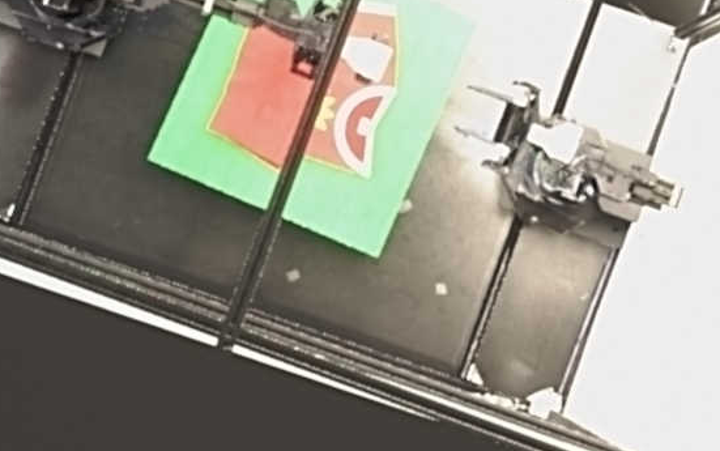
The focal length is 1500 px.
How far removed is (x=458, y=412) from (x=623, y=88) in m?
1.236

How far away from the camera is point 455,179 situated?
2.741 metres

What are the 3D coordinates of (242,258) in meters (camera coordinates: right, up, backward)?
(-0.207, -0.058, -2.713)

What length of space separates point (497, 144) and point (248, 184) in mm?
507

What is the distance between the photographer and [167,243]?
106.52 inches

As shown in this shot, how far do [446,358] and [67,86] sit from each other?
82.2cm

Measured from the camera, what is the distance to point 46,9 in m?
2.600

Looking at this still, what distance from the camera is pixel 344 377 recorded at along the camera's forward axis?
1687 millimetres

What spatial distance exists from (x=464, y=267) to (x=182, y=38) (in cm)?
65.0

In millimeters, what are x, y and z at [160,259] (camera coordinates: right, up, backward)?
(-349, -59, -2704)

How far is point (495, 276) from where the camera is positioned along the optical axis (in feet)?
8.939

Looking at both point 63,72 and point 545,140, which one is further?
point 63,72

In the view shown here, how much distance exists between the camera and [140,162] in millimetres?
2706

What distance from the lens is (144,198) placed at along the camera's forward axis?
8.874 feet

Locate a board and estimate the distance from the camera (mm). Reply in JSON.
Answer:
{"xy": [429, 62], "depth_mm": 2671}

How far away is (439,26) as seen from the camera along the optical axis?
2.674 meters

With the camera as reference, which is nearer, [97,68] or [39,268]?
[39,268]

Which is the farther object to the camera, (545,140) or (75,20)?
(75,20)
